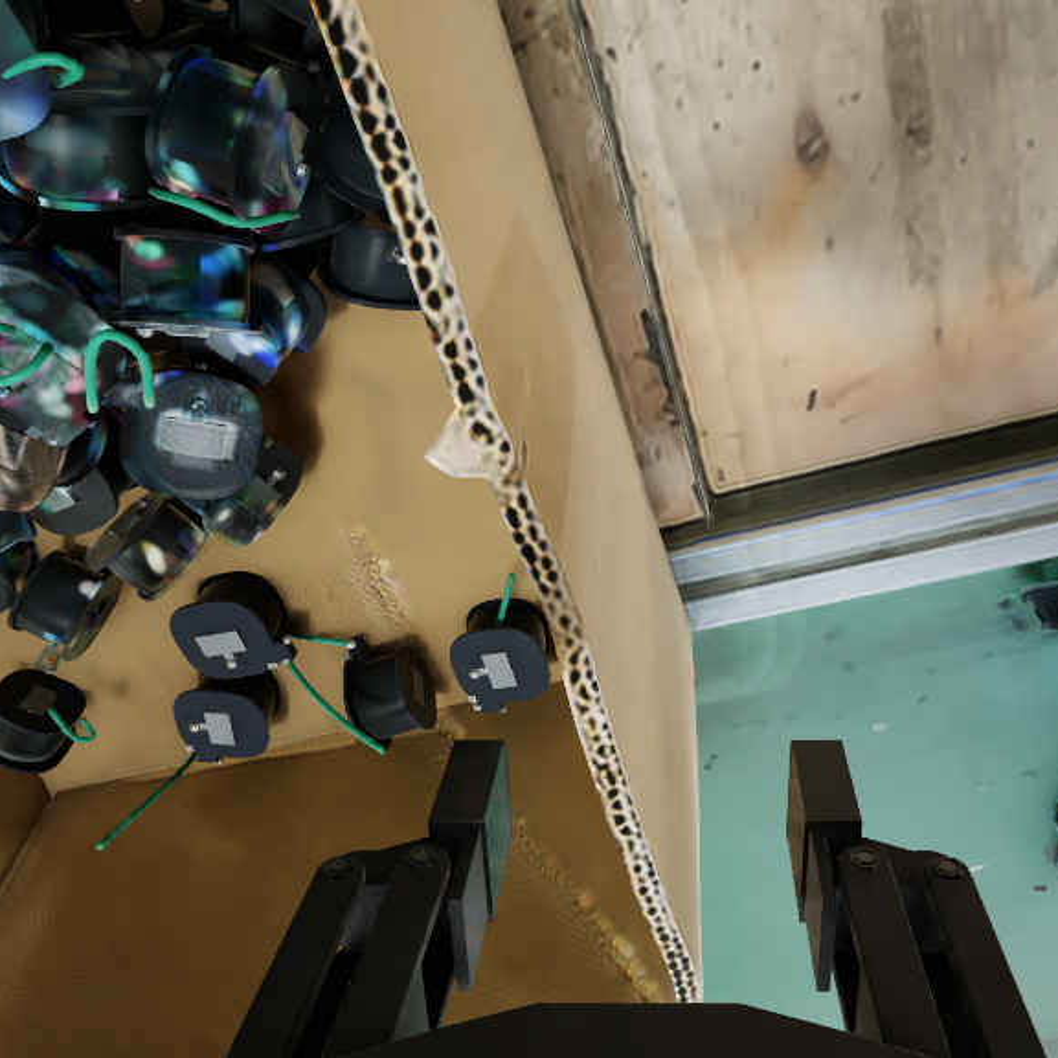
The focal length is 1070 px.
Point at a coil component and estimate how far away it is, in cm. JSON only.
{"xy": [261, 157], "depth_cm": 23.1}
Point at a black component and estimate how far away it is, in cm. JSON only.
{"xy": [226, 711], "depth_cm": 40.4}
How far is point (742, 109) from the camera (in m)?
0.329
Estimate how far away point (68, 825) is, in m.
0.442
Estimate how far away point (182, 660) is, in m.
0.419
